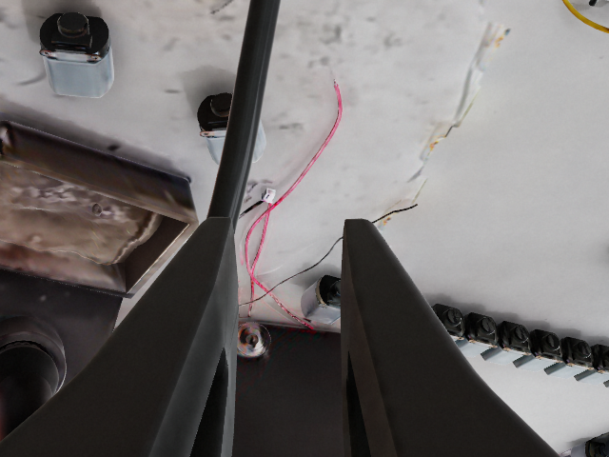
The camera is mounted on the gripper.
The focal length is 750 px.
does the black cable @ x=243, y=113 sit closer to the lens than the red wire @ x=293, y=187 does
Yes

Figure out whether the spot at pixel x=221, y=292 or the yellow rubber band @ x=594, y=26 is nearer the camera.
spot at pixel x=221, y=292

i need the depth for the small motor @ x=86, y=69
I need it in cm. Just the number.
21.1

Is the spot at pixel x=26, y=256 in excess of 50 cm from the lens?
No

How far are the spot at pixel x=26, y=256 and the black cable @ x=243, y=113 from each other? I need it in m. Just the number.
0.201

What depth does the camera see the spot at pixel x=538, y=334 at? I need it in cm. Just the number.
37.4

